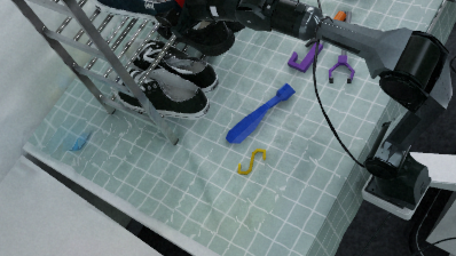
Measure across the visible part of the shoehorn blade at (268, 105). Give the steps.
Real span ≈ 19.3 cm
Edge pixels: (229, 142), (290, 85)
Span in pixels = √((290 − 229)² + (142 − 85)²) = 83 px
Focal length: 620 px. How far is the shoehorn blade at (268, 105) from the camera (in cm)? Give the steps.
Distance from the camera = focal length × real span / span in pixels = 620 × 19.3 / 83 = 144.2 cm
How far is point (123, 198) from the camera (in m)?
1.471
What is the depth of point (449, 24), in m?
1.546
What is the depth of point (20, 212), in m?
1.582
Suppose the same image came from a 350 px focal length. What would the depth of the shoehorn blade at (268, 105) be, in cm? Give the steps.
Distance from the camera = focal length × real span / span in pixels = 350 × 19.3 / 83 = 81.4 cm
